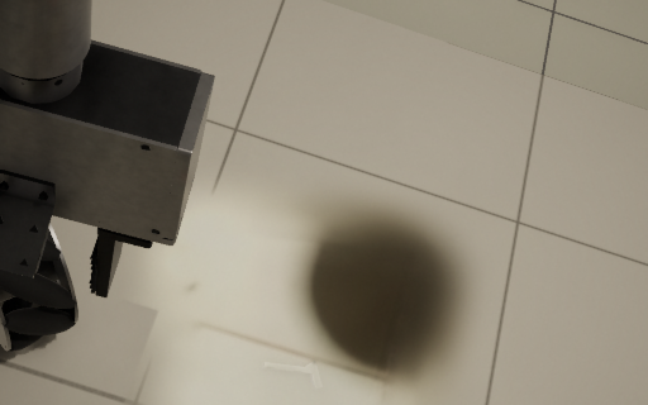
Point (517, 60) or point (17, 103), which one's closer?
=> Point (17, 103) is closest.
Give me the range from the camera to point (529, 49). I need it in m.
=> Estimated at 1.564 m.
I need the actual distance from point (613, 42) to point (517, 60), not the on-screen one. I need it in m.
=> Straight line: 0.175 m.
Farther one, point (41, 113) or point (613, 42)?
=> It would be point (613, 42).
How far does the camera sit from point (36, 76)? I need it in m.
=> Maybe 0.402 m.
I need to know if point (104, 204) is closer than 0.6 m to the camera. (Y/N)
=> Y
